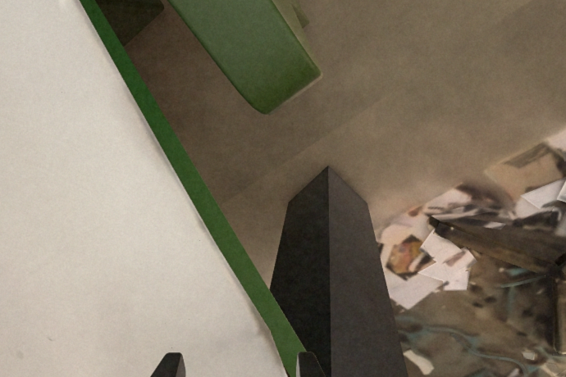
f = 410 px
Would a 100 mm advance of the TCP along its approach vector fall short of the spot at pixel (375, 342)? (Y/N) Y
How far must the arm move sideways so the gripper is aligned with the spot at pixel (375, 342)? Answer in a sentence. Measured sideways from the fingers, the position of the spot at pixel (375, 342) is 142 mm right.
